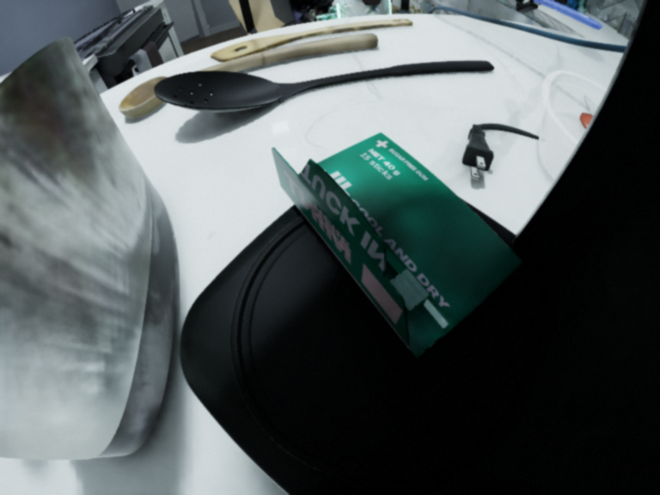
i need the depth for the wooden spatula @ 227,55

About 33.2 cm

What's the straight distance from the wooden spatula @ 227,55 over to the surface at 470,49?

About 33.0 cm

The green packet @ 432,267 is how far from the camera?

About 9.9 cm

Distance of the black slotted spoon @ 216,82 from the lens?

About 25.2 cm

How far does the surface at 470,49 lie from the point of view of this shot?

About 30.9 cm

does the camera sit more than 50 cm from the black power plug @ 479,155
(Y/N)

N

